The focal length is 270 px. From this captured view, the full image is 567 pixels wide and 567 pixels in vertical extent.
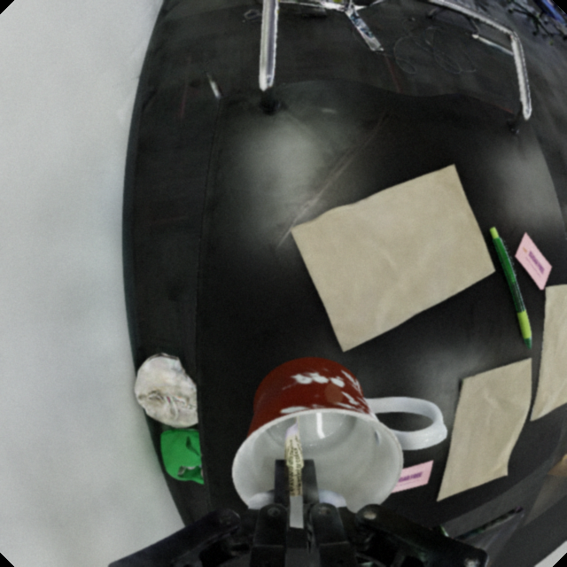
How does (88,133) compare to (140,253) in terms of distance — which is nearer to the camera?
(88,133)

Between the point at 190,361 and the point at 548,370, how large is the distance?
129.1 centimetres

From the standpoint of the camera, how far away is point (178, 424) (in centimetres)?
107.2

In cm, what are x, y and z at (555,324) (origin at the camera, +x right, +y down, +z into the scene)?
(31.8, 4.8, 19.8)

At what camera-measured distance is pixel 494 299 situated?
7.98 inches

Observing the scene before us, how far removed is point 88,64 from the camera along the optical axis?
0.64 metres

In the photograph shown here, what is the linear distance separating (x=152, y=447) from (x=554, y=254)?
5.140 ft

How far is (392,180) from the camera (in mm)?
205

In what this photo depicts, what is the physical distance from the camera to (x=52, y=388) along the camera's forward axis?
56.9 centimetres

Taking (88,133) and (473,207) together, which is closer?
(473,207)

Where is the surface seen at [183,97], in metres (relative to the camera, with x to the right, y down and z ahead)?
(-0.560, -1.042, 1.191)

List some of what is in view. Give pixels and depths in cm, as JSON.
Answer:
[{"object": "pink sweetener sachet", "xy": [525, 256], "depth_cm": 19.8}, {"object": "brown paper", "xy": [346, 247], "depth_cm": 20.4}]

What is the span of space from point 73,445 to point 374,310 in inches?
39.17

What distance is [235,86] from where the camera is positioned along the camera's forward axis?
46.71 inches

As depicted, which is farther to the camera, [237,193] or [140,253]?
[140,253]

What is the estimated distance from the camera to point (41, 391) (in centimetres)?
51.8

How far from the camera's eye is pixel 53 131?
0.57m

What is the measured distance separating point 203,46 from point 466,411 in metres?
2.02
